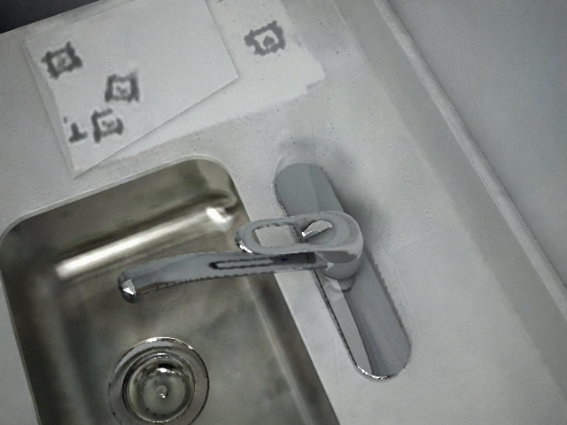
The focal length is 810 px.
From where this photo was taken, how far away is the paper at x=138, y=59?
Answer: ~96.5 centimetres
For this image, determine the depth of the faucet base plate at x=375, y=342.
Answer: ~78.3 centimetres
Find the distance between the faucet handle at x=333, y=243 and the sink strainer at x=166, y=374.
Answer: ~34.7 centimetres
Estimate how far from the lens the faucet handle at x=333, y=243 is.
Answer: ~73.1 centimetres
